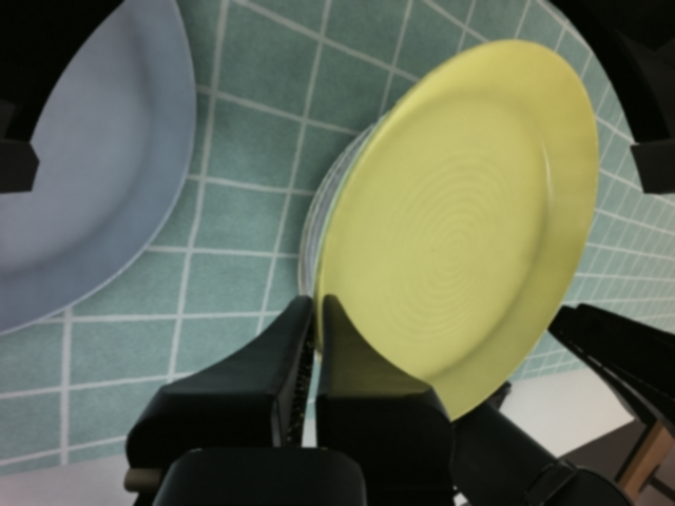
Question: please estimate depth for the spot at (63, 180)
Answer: That's 13.9 cm.

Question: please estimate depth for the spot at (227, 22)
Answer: That's 15.0 cm.

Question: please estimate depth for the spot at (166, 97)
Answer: That's 13.9 cm.

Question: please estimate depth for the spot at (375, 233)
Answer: That's 14.9 cm.

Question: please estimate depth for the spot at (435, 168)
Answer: That's 15.5 cm.

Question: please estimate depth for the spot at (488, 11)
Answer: That's 21.7 cm.

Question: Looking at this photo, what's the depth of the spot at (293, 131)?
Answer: The camera is 18.2 cm from the spot at (293, 131).

